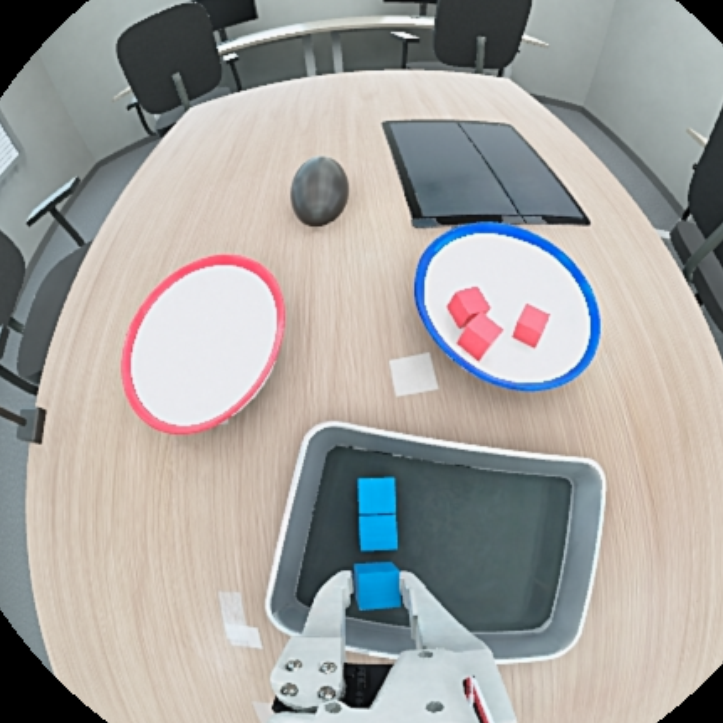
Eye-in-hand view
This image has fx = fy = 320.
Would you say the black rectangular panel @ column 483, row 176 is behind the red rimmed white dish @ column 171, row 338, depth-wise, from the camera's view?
yes
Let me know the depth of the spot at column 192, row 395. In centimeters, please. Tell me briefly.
Roughly 21.6 cm from the viewpoint.
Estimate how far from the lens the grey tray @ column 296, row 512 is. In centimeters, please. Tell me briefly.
Roughly 16.7 cm from the viewpoint.
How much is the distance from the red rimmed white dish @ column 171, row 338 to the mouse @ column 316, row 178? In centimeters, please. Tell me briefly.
Best guess: 19.5 cm.
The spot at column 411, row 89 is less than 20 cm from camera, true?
no
